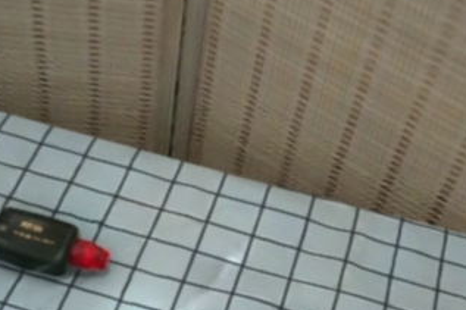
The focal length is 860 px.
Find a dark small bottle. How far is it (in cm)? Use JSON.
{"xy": [43, 243], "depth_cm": 77.5}
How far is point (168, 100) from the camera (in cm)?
112.2
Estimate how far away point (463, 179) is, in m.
0.941
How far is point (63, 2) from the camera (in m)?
1.007
